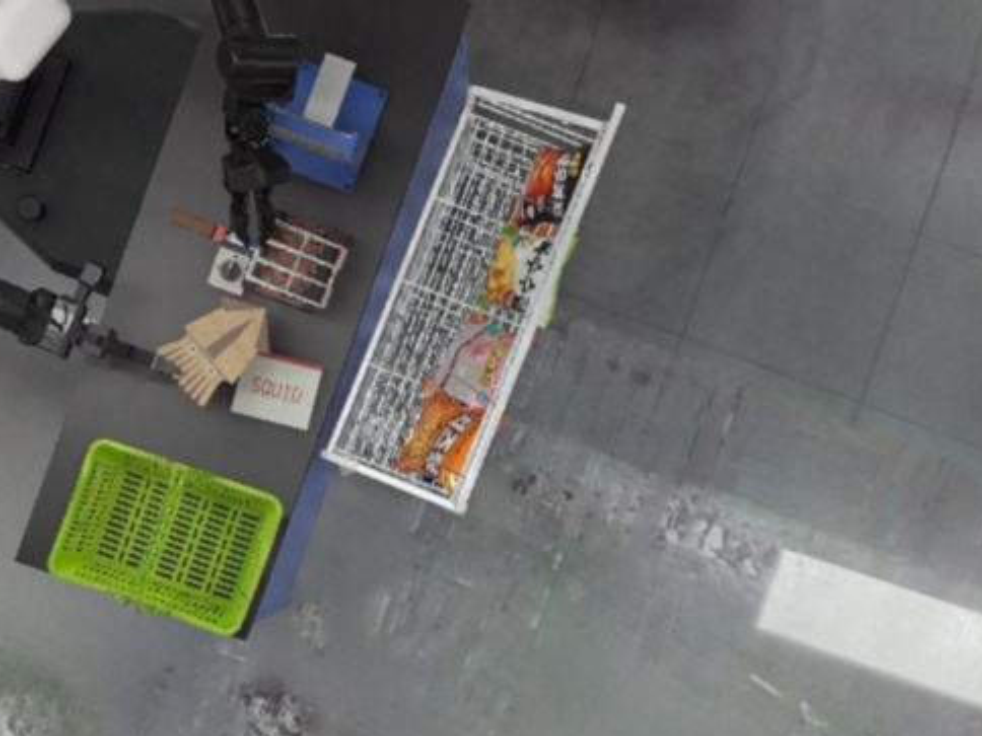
Quick one: depth of the white box? I need it in metres. 4.34
How much is the width of the green shopping basket? I need it in metres. 0.35
